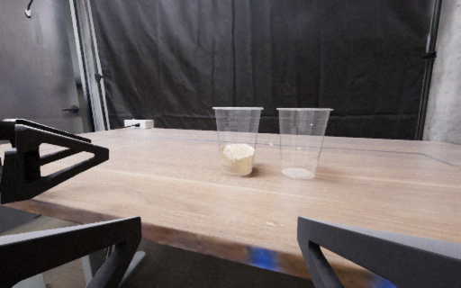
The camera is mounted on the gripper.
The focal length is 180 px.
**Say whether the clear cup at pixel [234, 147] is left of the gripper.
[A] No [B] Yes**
[A]

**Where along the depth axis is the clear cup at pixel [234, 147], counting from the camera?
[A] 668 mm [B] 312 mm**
[B]

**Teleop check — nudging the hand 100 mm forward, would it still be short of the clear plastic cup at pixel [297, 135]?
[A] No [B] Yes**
[B]

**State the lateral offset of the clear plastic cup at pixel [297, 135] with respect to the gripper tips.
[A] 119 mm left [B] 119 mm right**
[B]

